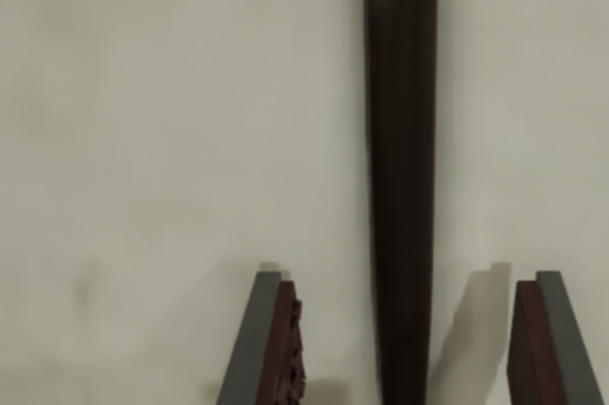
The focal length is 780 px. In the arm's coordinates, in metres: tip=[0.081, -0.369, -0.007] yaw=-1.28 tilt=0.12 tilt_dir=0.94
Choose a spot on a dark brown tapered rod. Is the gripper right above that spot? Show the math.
Dark brown tapered rod: at (395, 165)
Spot straight below the gripper: (413, 275)
Error right in the picture ≈ -0.003 m
Error up in the picture ≈ 0.021 m
Picture right, in the arm's axes = (cos(yaw), sin(yaw)) = (cos(-1.28), sin(-1.28)) = (0.287, -0.958)
Picture up, in the arm's axes = (-sin(yaw), cos(yaw)) = (0.958, 0.287)
Move = error right × picture right + error up × picture up = -0.003 × (0.287, -0.958) + 0.021 × (0.958, 0.287) = (0.019, 0.009) m
New position = tip + move = (0.081, -0.369) + (0.019, 0.009) = (0.100, -0.360) m
Distance to move = √(0.019² + 0.009²) = 0.021 m
Lined up (within 0.02 m)? 0.021 ≥ 0.02, so no
